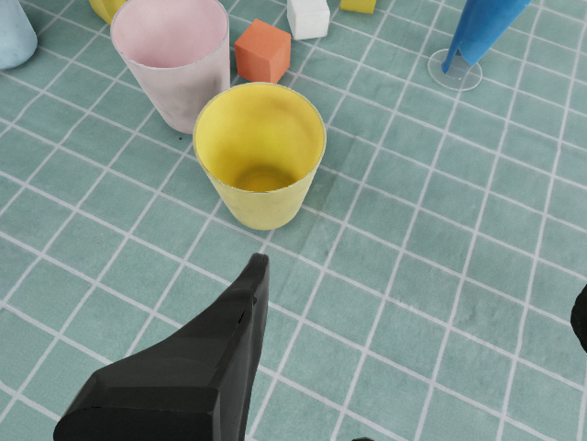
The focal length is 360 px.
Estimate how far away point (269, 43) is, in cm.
30.0
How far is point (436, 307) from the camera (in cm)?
25.7
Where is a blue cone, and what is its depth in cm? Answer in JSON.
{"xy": [483, 16], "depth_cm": 27.3}
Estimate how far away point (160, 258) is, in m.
0.263
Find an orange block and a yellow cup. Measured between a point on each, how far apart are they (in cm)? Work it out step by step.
Orange block: pixel (263, 46), depth ≈ 29.9 cm
Yellow cup: pixel (267, 178), depth ≈ 28.8 cm
Difference across the image ≈ 11.0 cm
Depth difference = 29.9 − 28.8 = 1.1 cm
Distance = √(difference across the image² + depth difference²) = √(11.0² + 1.1²) = 11.1 cm
